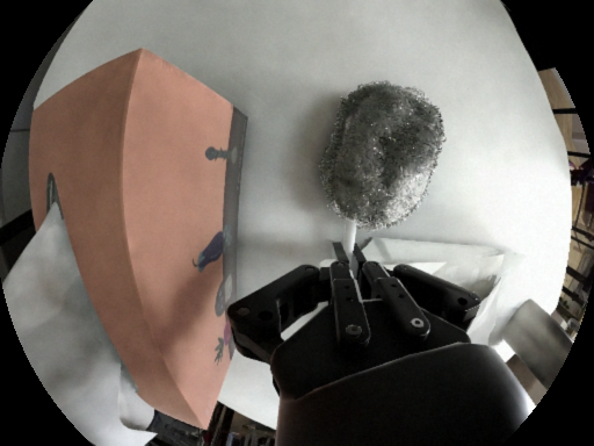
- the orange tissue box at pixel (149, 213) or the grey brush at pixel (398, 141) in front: The orange tissue box
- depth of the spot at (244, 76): 5 inches
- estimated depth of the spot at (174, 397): 3 inches
